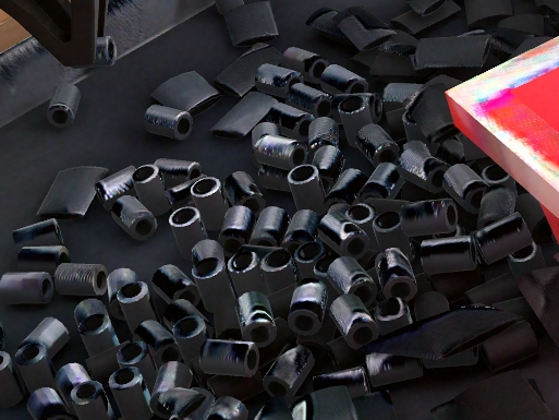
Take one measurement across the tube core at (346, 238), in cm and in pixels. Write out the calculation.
Physical size ~ 2.1 cm
Edge pixels: (322, 219), (364, 253)
Size in the image = sqrt((364 - 322)**2 + (253 - 219)**2) = 54 px
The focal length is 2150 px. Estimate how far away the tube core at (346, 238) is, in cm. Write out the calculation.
Depth = focal length * physical size / size in the image = 2150 * 2.1 / 54 = 83.6 cm
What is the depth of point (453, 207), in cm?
80.4
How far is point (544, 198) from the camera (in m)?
0.587
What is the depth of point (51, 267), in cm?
87.7
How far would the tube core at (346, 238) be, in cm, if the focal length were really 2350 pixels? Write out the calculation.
Depth = focal length * physical size / size in the image = 2350 * 2.1 / 54 = 91.4 cm
